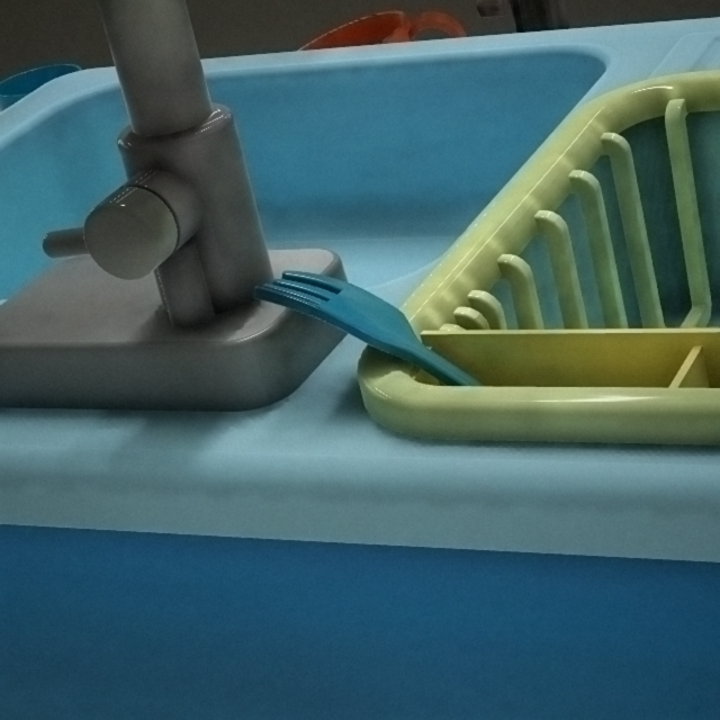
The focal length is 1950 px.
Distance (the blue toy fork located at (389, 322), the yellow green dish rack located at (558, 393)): 50 mm
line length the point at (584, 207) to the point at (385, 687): 134 mm
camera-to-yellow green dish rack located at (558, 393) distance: 371 mm
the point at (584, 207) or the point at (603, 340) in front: The point at (603, 340)
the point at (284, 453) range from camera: 392 mm
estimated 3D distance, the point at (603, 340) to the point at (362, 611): 79 mm
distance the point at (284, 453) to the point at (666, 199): 183 mm
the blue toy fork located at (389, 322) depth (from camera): 408 mm
